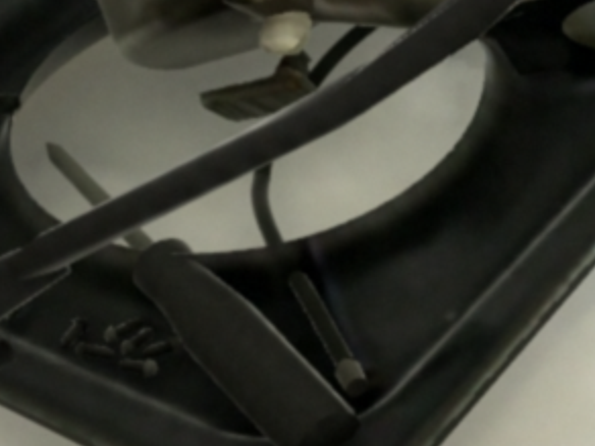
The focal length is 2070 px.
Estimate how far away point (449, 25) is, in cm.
27.0
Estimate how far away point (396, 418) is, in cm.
45.6
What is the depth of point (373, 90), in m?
0.277
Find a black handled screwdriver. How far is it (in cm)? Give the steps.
Pixel: (255, 367)
Opposite edges: (203, 369), (261, 313)
Size in the image = √((261 - 203)² + (369 - 313)²) = 81 px
Actual size ≈ 1.8 cm
Distance = focal length × actual size / size in the image = 2070 × 1.8 / 81 = 46.0 cm
